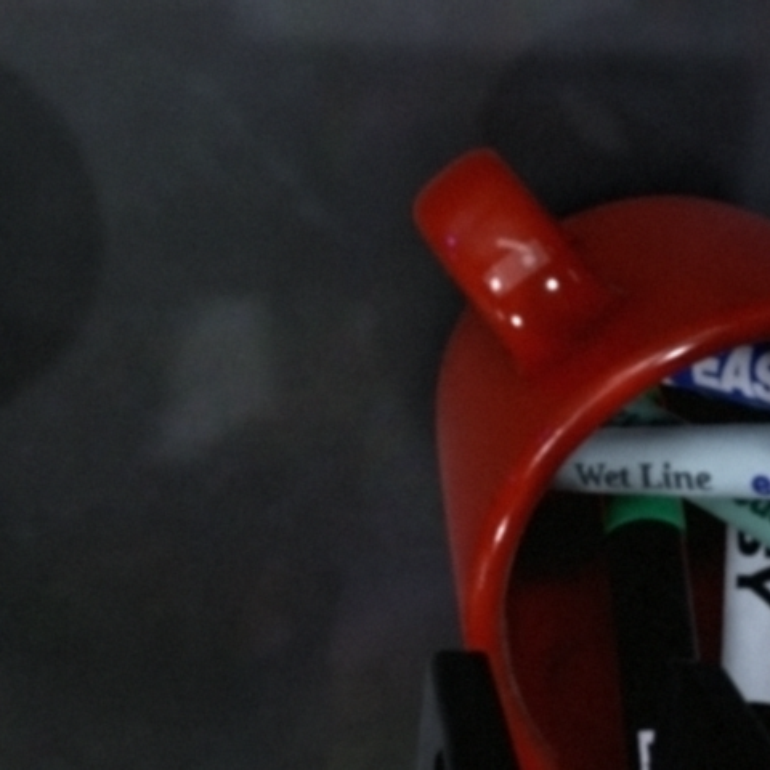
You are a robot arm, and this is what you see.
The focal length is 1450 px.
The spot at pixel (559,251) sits 0.071 meters from the gripper's fingertips.
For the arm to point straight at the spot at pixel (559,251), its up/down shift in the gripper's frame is 0.047 meters up.
